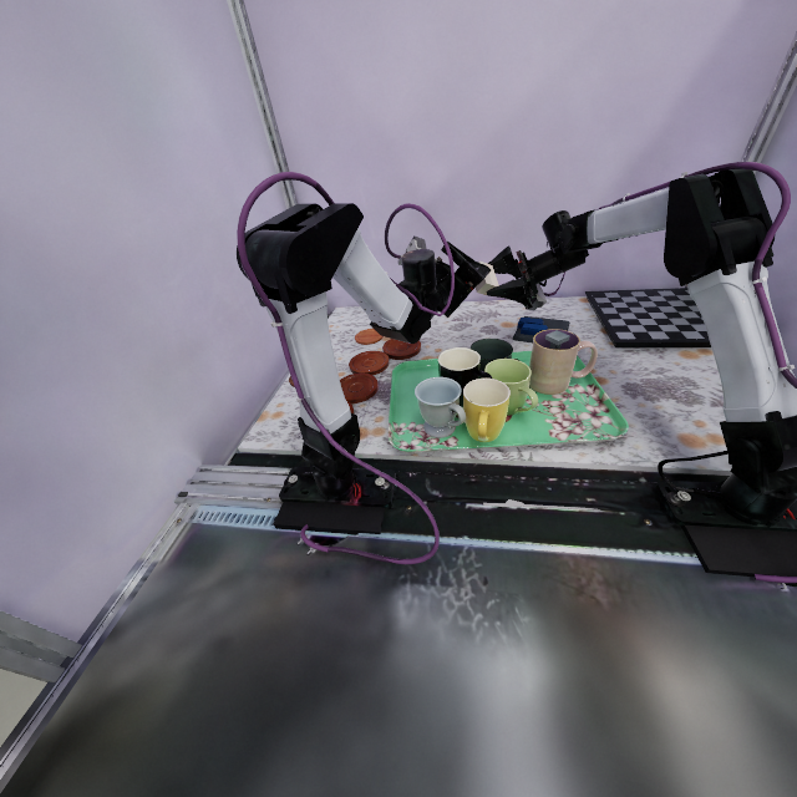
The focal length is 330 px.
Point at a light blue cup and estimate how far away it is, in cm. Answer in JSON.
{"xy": [445, 406], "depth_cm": 59.3}
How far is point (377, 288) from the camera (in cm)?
47.2
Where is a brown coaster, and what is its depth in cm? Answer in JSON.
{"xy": [351, 390], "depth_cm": 81.2}
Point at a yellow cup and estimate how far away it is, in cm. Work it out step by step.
Location: (485, 400)
Edges: (486, 378), (486, 442)
Span in pixels = 442 - 378 = 64 px
Actual span ≈ 12.3 cm
Depth = focal length × actual span / span in pixels = 330 × 12.3 / 64 = 63.4 cm
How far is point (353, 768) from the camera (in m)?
0.327
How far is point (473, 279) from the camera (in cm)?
64.8
